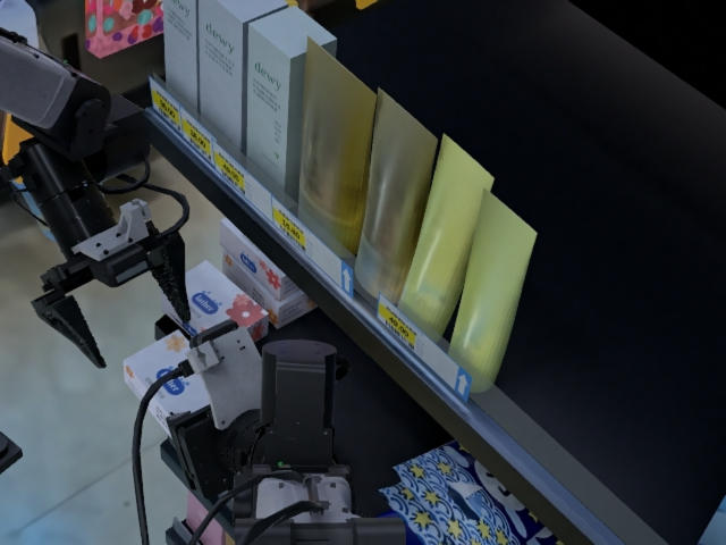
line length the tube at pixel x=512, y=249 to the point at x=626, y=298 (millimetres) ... 210
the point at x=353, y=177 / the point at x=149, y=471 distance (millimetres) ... 1658
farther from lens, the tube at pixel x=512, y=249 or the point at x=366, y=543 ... tube at pixel x=512, y=249
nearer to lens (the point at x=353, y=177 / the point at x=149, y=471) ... point at x=353, y=177
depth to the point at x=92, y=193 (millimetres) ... 1109
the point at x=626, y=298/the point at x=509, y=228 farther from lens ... point at x=626, y=298
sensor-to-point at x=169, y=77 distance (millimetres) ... 1010
